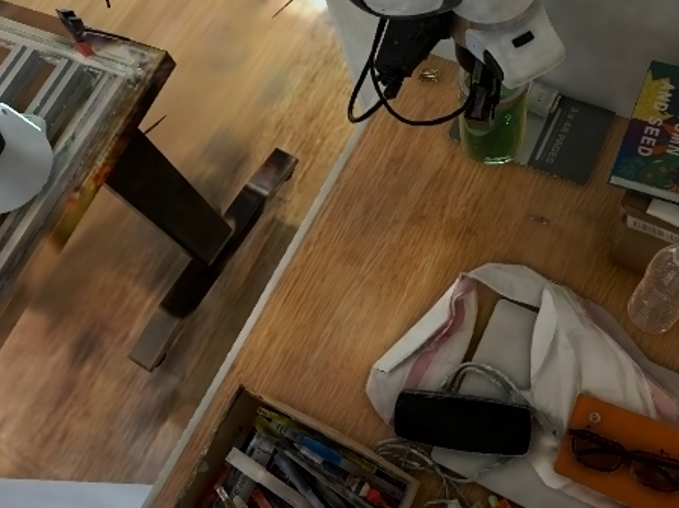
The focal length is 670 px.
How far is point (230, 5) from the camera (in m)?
2.103
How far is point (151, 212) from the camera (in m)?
1.348
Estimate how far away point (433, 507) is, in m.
0.803
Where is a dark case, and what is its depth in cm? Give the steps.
Location: (468, 422)
Edges: (393, 412), (532, 432)
Span in the image = sqrt((532 - 393)^2 + (432 - 412)^2) = 140 px
Real span ≈ 16.6 cm
Depth = focal length * real span / span in the image = 670 * 16.6 / 140 = 79.4 cm
